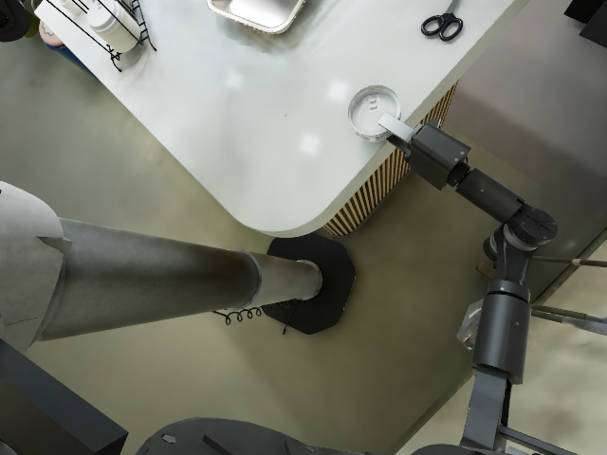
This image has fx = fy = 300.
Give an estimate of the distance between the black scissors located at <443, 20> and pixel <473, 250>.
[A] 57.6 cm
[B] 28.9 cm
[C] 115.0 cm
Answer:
C
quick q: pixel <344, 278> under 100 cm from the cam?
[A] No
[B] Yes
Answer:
A
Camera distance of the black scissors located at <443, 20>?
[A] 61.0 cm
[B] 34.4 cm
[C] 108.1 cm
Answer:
A
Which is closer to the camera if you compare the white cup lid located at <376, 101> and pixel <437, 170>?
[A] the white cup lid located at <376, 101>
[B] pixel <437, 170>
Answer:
B
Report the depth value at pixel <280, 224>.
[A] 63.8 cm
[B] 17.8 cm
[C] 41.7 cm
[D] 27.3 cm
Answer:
A
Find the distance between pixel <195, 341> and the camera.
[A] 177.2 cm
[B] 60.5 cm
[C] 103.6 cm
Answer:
A
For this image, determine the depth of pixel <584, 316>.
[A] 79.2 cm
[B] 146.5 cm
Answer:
A
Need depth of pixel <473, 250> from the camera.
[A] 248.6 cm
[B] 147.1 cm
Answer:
B
